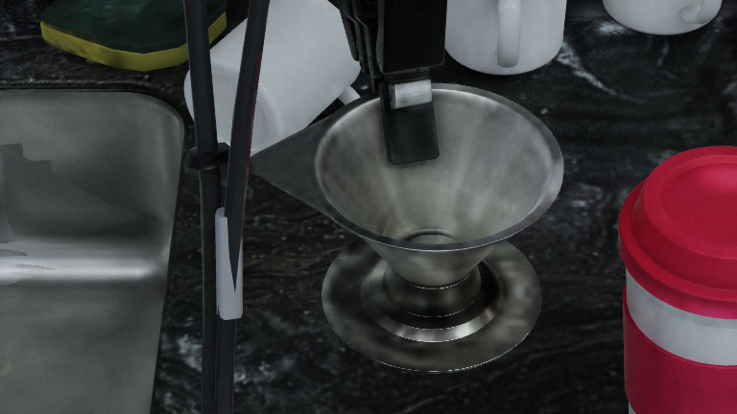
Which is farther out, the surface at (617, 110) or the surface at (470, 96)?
the surface at (617, 110)
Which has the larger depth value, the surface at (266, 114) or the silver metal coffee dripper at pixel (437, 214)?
the surface at (266, 114)
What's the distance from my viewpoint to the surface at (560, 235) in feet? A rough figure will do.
4 ft
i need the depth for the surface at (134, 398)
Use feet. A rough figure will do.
4 ft
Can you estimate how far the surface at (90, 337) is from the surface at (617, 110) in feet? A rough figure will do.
1 ft
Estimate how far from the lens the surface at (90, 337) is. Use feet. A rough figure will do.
4 ft
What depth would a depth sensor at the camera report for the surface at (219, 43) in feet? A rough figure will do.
4 ft
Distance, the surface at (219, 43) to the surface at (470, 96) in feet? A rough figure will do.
1 ft
